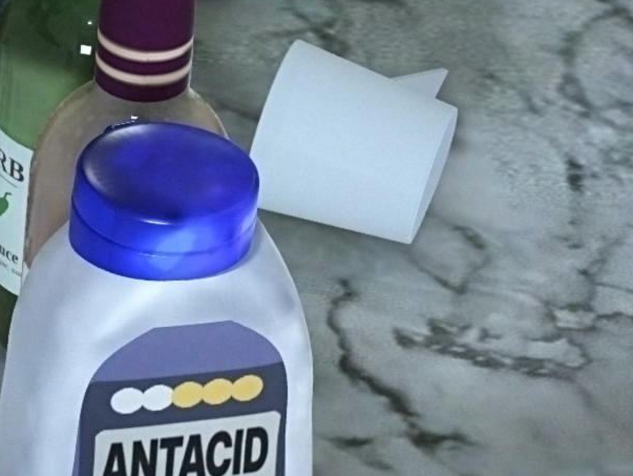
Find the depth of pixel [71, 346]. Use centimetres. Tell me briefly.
Close to 65.2 cm.
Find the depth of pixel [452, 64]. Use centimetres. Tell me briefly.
Close to 97.6 cm.
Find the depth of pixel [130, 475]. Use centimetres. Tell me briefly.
Close to 67.1 cm.
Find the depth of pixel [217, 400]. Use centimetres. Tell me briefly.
Close to 66.6 cm.
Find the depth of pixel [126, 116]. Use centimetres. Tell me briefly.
Close to 71.3 cm.
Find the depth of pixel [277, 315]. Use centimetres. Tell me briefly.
Close to 66.2 cm.
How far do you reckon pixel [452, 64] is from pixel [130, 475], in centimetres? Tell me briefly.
Close to 33.4 cm.
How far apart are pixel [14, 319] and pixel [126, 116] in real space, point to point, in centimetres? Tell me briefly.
About 6.2 cm, straight-line.
